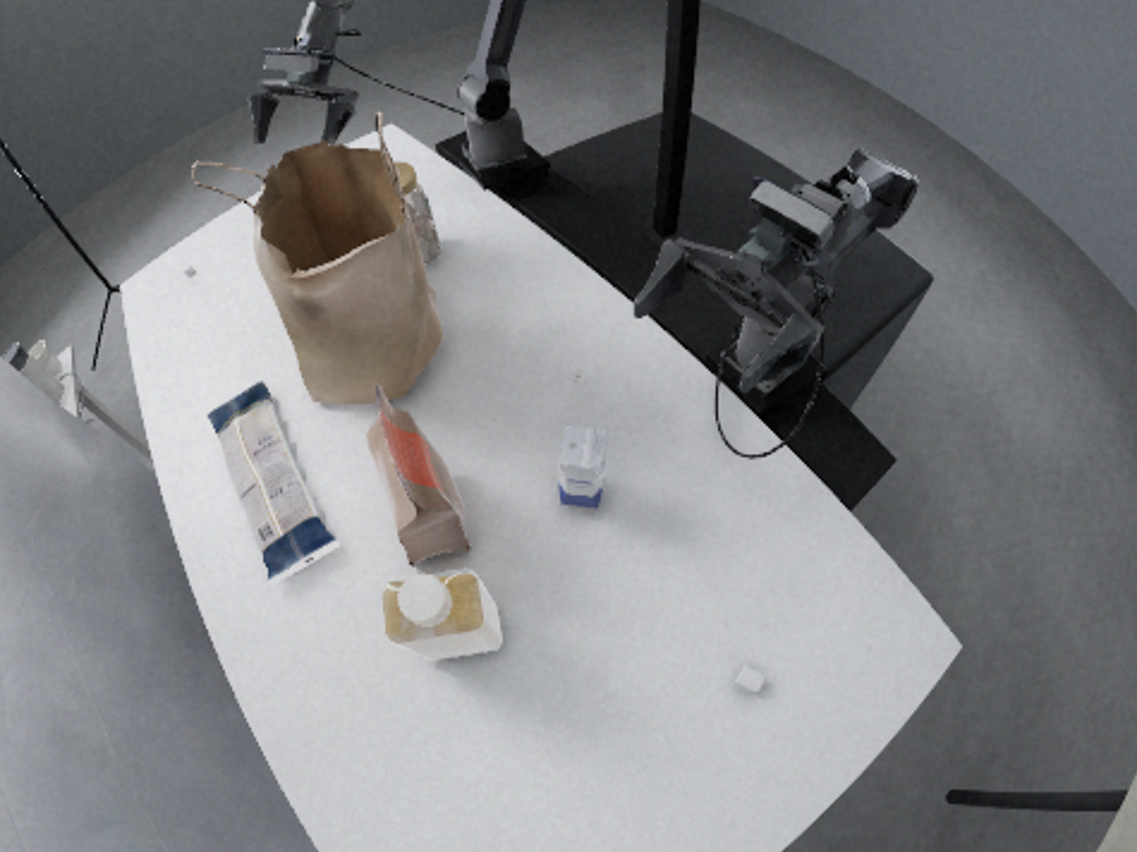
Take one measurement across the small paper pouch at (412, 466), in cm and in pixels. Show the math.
Real size ≈ 16.2 cm
Edges: (393, 406), (440, 552)
Size in pixels = √((440 − 393)² + (552 − 406)²) = 153 px
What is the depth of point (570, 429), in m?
0.535
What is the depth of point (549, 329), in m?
0.727
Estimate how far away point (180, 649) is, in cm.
100.9
